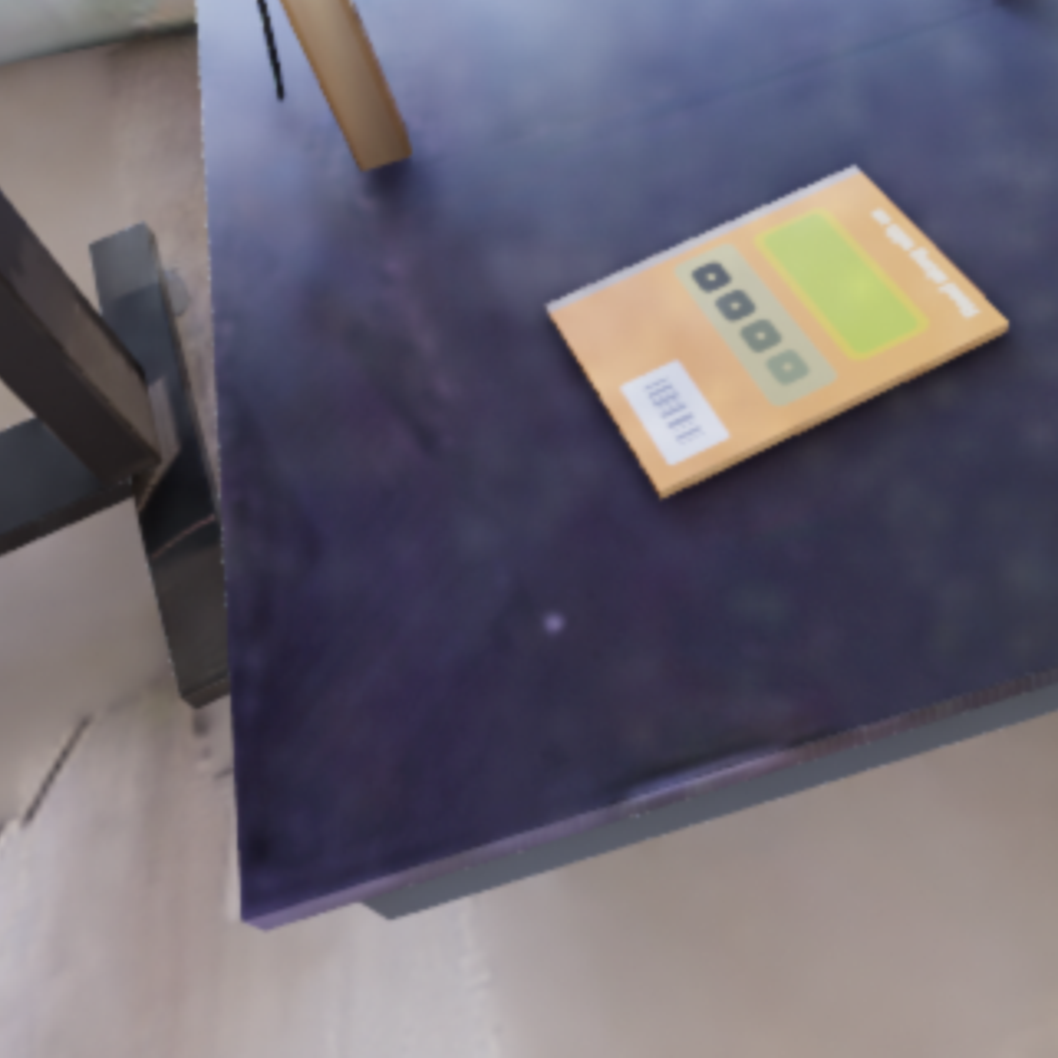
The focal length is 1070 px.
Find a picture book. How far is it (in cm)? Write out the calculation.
Position in the image: (693, 341)
Edges: (603, 402), (931, 244)
Apparent span = sqrt((931 - 603)^2 + (402 - 244)^2) = 364 px
True span: about 19.4 cm
Distance from the camera = focal length * true span / apparent span = 1070 * 19.4 / 364 = 57.0 cm
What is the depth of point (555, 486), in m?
0.526
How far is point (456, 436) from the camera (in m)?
0.552
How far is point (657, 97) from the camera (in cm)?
68.0
